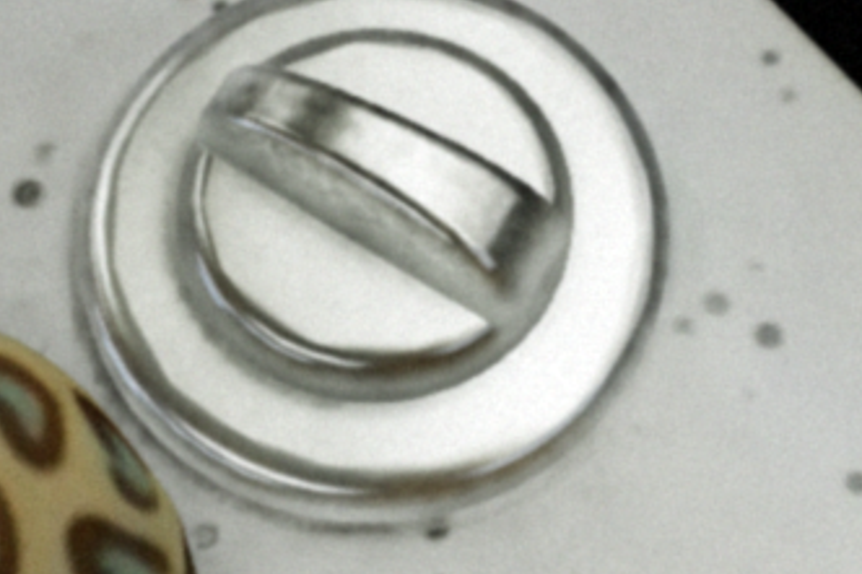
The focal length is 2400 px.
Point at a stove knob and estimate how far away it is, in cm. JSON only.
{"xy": [395, 232], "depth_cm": 20.5}
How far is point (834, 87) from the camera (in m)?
0.234
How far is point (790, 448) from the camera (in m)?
0.216
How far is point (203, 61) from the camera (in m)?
0.223
